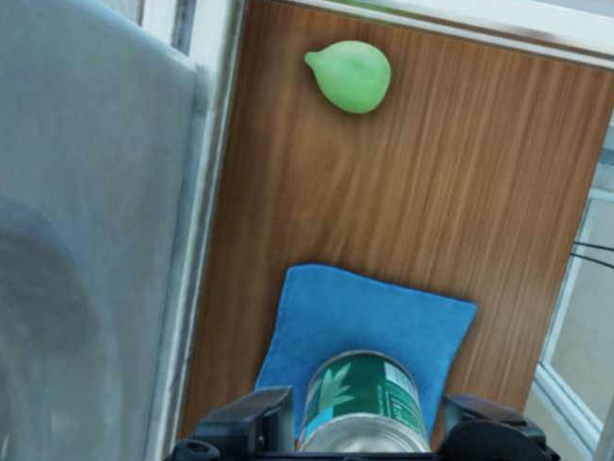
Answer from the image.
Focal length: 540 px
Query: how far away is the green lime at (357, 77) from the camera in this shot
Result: About 0.265 m
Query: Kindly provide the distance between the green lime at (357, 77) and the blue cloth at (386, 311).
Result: About 0.128 m
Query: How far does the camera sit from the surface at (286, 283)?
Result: About 0.308 m
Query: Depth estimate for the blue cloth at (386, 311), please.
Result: About 0.304 m
